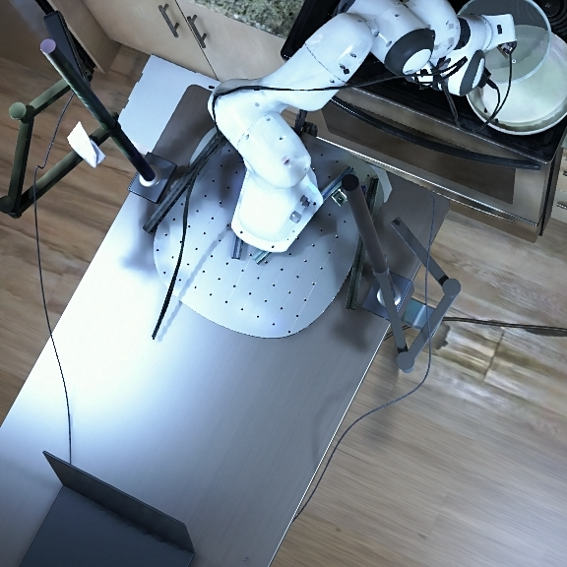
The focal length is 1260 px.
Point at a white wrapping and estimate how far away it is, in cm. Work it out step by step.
Pixel: (83, 143)
Edge pixels: (72, 130), (98, 164)
Span in the image = sqrt((98 - 72)^2 + (164 - 130)^2) = 43 px
Physical span: about 8.8 cm
Depth = focal length * physical span / span in the image = 1260 * 8.8 / 43 = 257.9 cm
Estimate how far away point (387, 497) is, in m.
3.883
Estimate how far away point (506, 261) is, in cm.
401.9
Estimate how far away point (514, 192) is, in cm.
351.7
